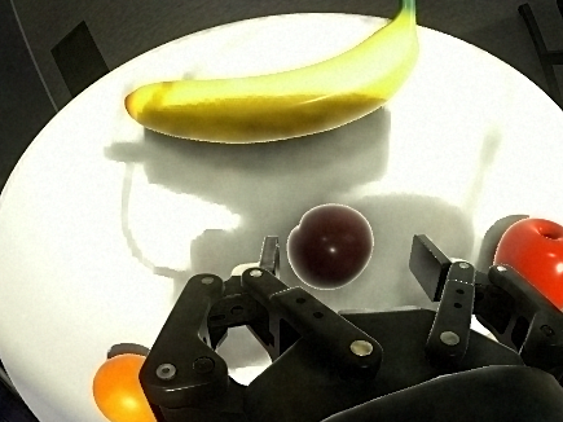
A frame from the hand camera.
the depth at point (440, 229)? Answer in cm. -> 20.3
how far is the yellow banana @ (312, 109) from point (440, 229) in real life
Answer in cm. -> 13.3
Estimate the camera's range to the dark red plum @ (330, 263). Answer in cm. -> 15.4
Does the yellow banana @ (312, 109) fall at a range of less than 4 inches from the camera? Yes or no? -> No.
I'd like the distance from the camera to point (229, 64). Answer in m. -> 0.169
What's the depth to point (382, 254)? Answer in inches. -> 8.2
